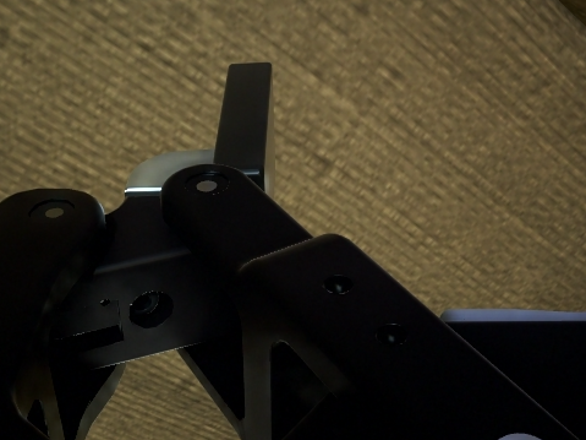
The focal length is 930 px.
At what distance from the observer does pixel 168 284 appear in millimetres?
116

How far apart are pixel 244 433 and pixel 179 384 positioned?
20.4 cm

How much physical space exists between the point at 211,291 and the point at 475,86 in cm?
16.6

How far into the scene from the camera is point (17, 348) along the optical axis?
0.092 meters

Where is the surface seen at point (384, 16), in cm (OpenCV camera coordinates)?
(2.5, -5.5, 24.9)

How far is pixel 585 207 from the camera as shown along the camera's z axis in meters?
0.294

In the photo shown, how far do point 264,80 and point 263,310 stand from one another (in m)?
0.060

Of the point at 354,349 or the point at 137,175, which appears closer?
the point at 354,349

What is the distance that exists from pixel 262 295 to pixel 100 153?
0.172 m

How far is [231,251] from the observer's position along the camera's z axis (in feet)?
0.343

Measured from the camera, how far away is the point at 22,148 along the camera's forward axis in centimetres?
25.4

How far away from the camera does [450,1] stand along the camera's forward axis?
9.75 inches

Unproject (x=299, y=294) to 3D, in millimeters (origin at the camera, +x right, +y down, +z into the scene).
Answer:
(1, 7, 92)

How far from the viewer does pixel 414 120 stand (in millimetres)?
268

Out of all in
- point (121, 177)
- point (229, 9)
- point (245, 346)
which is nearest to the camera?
point (245, 346)

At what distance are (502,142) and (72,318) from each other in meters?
0.189

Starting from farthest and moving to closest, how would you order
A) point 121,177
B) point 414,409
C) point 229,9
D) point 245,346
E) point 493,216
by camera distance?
point 493,216 > point 121,177 > point 229,9 > point 245,346 > point 414,409

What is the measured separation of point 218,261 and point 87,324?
0.073ft

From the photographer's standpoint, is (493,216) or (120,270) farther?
(493,216)

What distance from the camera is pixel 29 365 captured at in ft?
0.307

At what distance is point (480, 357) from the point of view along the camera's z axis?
8.4cm

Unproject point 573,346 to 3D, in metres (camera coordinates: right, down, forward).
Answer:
(0.028, 0.013, 0.094)

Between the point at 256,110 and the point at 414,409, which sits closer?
the point at 414,409
